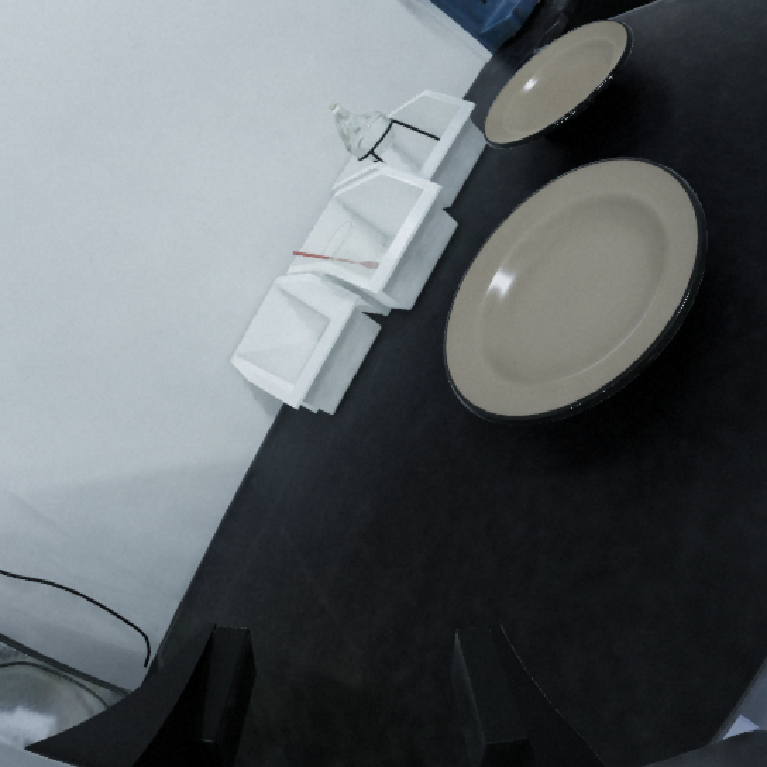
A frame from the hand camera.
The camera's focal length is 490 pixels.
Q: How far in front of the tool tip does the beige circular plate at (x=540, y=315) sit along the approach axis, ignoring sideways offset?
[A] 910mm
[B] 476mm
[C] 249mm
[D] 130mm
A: C
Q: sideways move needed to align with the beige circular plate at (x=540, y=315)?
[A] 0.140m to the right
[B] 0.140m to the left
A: A
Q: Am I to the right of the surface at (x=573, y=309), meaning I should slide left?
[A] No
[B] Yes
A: A
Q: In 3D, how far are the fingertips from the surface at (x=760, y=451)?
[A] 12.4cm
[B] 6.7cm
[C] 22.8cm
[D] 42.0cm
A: C
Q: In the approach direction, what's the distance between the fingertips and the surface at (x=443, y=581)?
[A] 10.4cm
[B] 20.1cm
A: B
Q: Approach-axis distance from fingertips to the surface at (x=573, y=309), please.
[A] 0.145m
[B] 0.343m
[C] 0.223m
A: C
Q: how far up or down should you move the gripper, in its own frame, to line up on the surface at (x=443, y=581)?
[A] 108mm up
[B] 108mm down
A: B
